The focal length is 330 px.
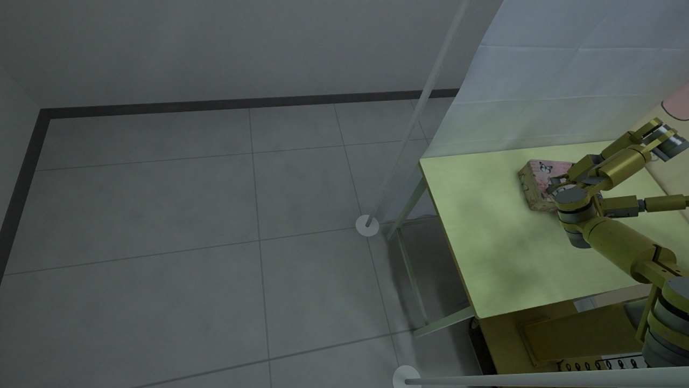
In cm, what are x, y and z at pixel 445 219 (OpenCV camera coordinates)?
(35.6, 8.8, 115.0)

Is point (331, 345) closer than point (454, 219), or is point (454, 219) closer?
point (454, 219)

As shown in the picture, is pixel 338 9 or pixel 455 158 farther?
pixel 338 9

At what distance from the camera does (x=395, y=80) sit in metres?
2.323

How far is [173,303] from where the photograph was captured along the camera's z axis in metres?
1.583

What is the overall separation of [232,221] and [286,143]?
634 millimetres

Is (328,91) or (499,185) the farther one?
(328,91)

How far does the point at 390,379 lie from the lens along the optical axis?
1536 millimetres

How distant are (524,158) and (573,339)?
2.297 feet

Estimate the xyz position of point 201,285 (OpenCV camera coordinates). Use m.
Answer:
(-0.721, 0.461, 1.640)

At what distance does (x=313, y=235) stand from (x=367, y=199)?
412mm

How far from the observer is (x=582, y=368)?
4.608ft

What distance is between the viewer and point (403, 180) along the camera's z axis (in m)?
2.120

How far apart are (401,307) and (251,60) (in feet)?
5.426

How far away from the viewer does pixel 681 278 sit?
0.569m

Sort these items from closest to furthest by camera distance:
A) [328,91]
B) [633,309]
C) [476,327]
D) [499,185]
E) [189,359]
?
[633,309] < [499,185] < [189,359] < [476,327] < [328,91]

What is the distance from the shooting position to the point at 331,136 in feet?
7.313

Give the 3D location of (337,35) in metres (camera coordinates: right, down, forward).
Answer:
(-0.043, -0.933, 1.921)

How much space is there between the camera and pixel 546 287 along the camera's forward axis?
1.068 meters

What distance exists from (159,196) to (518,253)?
1811mm

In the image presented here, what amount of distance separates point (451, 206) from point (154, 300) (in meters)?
1.446

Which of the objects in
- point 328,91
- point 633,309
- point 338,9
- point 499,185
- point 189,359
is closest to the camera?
point 633,309

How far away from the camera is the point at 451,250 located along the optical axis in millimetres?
1106
